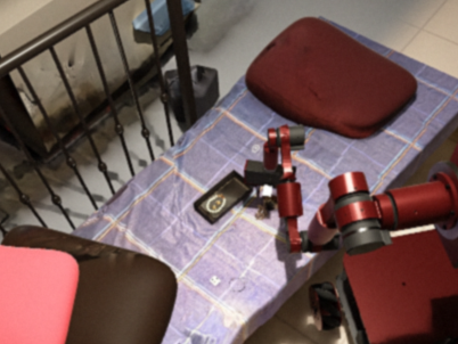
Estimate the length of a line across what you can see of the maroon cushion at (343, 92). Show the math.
Physical span ≈ 56.0 cm
Edges: (266, 46), (390, 120)
Apparent span = √((390 - 266)² + (120 - 46)²) = 144 px
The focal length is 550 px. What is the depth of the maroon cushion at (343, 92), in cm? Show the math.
Depth = focal length · physical span / apparent span = 550 · 56.0 / 144 = 213.9 cm
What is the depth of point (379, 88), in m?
2.003
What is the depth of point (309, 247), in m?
1.579
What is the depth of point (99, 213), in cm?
194.3
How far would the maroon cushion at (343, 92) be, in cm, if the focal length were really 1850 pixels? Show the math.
Depth = focal length · physical span / apparent span = 1850 · 56.0 / 144 = 719.4 cm
